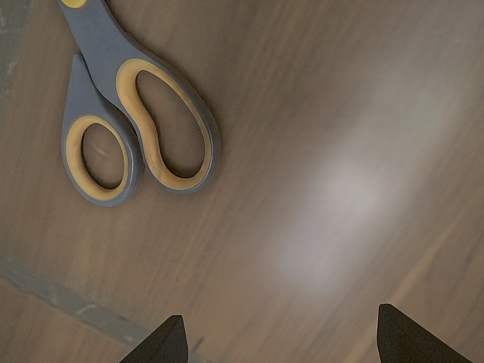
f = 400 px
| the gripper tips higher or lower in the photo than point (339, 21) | Lower. |
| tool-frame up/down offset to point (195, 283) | 7 cm down. |
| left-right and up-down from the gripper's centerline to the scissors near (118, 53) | 7 cm to the left, 6 cm up. |
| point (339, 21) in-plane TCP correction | 3 cm to the right, 8 cm up. |
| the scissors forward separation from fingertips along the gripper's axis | 11 cm. |
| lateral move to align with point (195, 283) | 5 cm to the left. |
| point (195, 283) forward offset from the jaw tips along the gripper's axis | 11 cm. |
